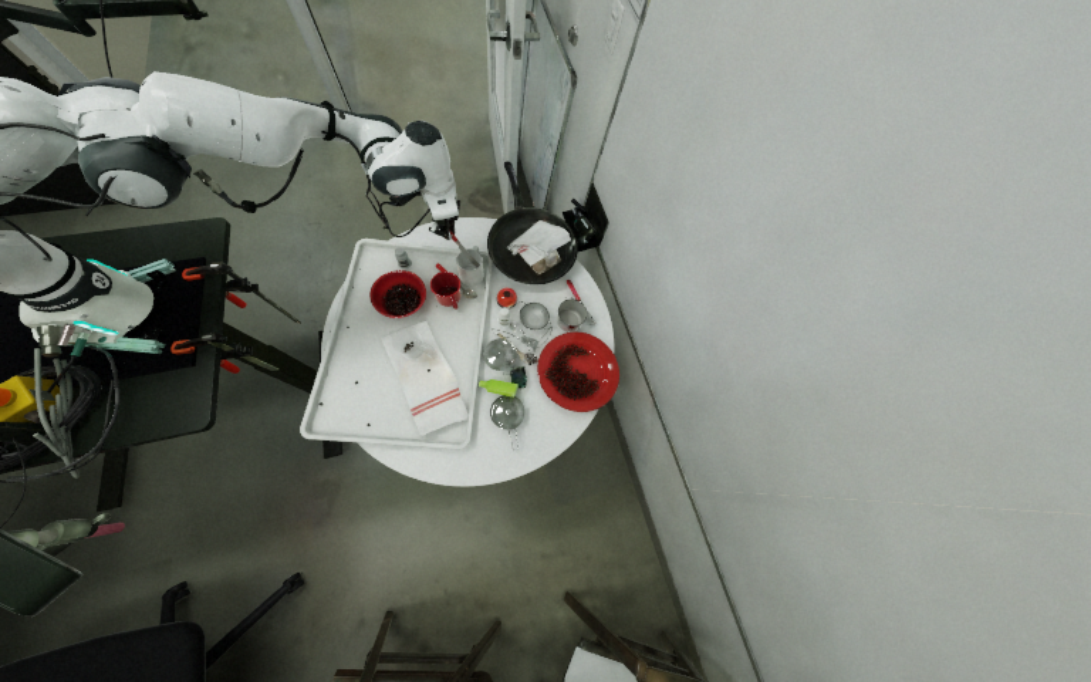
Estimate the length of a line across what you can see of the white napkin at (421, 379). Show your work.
Physical span ≈ 14.7 cm
Edge pixels: (402, 387), (450, 368)
Span in the image = √((450 - 402)² + (387 - 368)²) = 52 px
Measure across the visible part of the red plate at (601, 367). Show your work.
Physical span ≈ 26.0 cm
Edge pixels: (536, 372), (619, 372)
Span in the image = 619 - 536 = 83 px
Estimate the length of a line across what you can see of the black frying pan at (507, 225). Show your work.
Physical span ≈ 26.4 cm
Edge pixels: (491, 258), (544, 210)
Span in the image = √((544 - 491)² + (258 - 210)²) = 72 px
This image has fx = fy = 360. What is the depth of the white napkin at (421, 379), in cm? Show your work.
Depth = focal length · physical span / span in the image = 360 · 14.7 / 52 = 101.8 cm
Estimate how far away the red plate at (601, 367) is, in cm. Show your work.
Depth = focal length · physical span / span in the image = 360 · 26.0 / 83 = 112.8 cm
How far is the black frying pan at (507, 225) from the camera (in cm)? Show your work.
Depth = focal length · physical span / span in the image = 360 · 26.4 / 72 = 132.0 cm
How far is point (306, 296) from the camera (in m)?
1.871
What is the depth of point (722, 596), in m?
1.166
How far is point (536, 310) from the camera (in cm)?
118.1
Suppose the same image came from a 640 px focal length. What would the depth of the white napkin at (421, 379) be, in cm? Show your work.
Depth = focal length · physical span / span in the image = 640 · 14.7 / 52 = 180.9 cm
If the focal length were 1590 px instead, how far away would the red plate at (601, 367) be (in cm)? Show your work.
Depth = focal length · physical span / span in the image = 1590 · 26.0 / 83 = 498.1 cm
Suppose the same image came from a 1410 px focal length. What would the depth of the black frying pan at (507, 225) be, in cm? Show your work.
Depth = focal length · physical span / span in the image = 1410 · 26.4 / 72 = 517.0 cm
